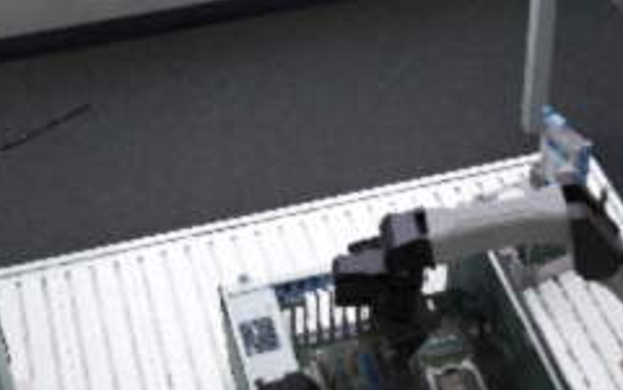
[request] How much farther into the scene does the surface at (385, 157) lie than the surface at (325, 373)?
A) 2.4m B) 0.8m C) 1.1m D) 1.7m
[reply] D) 1.7m
[request] Give me the range from the camera to the surface at (247, 224).
A) 1.2m B) 2.3m C) 0.6m
[reply] B) 2.3m
[request] Which is the closer of the two, the surface at (250, 209) or the surface at (42, 284)?
A) the surface at (250, 209) B) the surface at (42, 284)
[reply] B) the surface at (42, 284)
[request] Find the distance between the surface at (390, 375) and the camera.
A) 2.0m B) 1.2m
[reply] A) 2.0m
